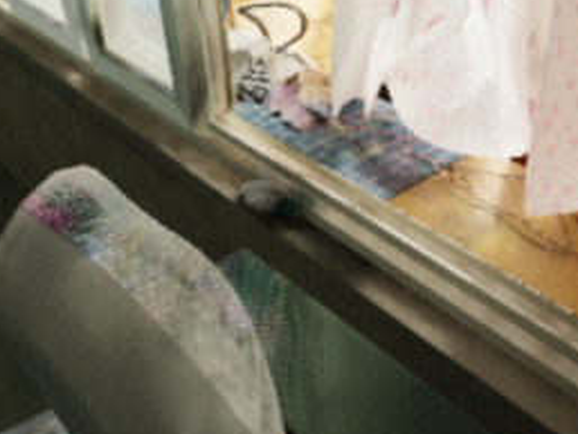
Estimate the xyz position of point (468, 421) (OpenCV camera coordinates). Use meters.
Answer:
(0.157, 0.180, 0.650)

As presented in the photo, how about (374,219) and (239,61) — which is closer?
(374,219)

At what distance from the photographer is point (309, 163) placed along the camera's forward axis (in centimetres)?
152.0

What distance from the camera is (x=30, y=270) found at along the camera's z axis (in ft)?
2.292

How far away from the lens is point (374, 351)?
719 mm

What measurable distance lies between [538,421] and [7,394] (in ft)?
5.290

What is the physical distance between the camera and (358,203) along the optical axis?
1.426m

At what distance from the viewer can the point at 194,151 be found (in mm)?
1666

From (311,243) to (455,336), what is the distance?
330 millimetres

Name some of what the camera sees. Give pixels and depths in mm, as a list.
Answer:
- mauve crumpled cloth (289, 109): 1716 mm

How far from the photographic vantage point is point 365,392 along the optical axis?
68.0 centimetres

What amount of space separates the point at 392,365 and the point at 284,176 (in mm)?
841

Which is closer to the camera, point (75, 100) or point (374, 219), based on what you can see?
point (374, 219)

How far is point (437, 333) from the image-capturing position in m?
1.191

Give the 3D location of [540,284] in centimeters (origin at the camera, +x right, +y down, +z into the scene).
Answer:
(42.2, 11.4, 126.2)

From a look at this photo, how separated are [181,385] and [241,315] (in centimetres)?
10.3

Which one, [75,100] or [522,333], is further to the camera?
[75,100]

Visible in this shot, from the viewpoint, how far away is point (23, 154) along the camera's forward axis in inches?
107.63
